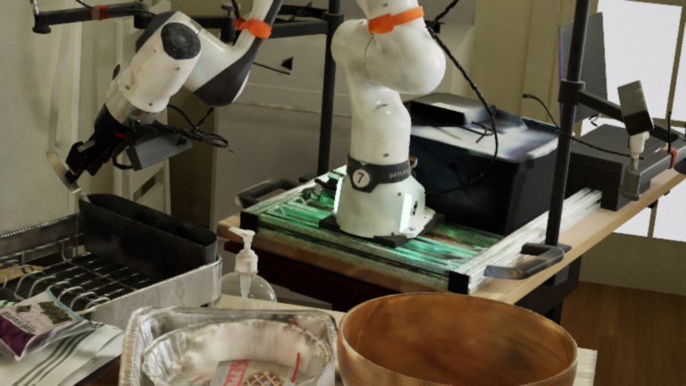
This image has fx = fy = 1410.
Between the silver knife at [73, 188] and the packet at [24, 324], the more distant from the lens is the silver knife.
For the spot at pixel [193, 47] versus the spot at pixel [347, 190], closer to the camera is the spot at pixel [193, 47].
Comparing how far the spot at pixel [104, 331] and the dish rack at [46, 244] are from the camera, the farther is the dish rack at [46, 244].
The camera sees the dark grey utensil holder at [123, 224] at a depth of 235 centimeters.
distance from the dark grey utensil holder at [123, 224] to the silver knife at [73, 188] is roughly 13 centimeters
